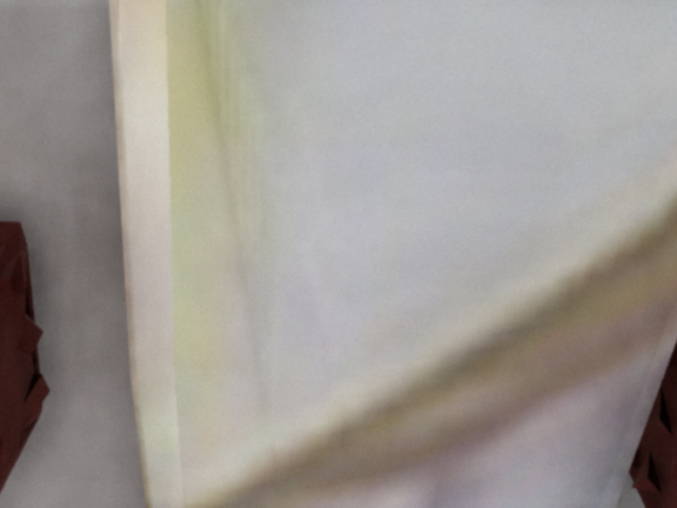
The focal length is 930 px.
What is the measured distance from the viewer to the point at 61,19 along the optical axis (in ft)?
0.249

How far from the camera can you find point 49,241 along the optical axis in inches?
3.25

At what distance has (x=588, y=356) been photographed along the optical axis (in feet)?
0.168

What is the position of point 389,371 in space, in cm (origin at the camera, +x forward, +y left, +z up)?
(4.4, -0.2, -0.6)

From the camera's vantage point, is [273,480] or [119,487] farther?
[119,487]

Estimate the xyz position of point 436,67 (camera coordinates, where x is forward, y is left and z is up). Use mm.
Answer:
(35, -4, 7)

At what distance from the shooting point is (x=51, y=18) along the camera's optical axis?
0.076 metres

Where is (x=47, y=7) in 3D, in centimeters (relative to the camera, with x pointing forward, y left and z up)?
(7.5, 2.3, 2.0)

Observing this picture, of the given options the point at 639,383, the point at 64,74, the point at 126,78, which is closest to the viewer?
the point at 126,78

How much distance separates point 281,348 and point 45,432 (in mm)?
57

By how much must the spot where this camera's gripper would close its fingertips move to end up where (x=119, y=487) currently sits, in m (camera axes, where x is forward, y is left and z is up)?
(0.018, 0.021, -0.017)

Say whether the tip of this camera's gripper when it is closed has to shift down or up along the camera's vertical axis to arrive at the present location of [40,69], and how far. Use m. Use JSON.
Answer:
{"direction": "up", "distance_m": 0.021}

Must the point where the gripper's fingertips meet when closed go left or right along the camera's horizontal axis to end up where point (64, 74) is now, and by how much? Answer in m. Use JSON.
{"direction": "left", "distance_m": 0.022}

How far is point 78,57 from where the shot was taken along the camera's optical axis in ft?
0.252

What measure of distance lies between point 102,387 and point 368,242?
0.056 metres

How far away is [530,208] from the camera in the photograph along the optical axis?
0.136 feet

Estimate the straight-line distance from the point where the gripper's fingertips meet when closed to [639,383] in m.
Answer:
0.026

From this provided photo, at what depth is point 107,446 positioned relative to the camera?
0.295ft

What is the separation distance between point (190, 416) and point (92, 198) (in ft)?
0.148

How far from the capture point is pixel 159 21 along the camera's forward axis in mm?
30

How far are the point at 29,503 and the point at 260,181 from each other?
70mm

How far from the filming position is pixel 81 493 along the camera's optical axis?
92mm

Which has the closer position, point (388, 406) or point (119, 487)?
point (388, 406)

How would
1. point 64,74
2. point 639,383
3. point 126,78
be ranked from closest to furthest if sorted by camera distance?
point 126,78, point 639,383, point 64,74

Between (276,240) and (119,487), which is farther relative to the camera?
(119,487)
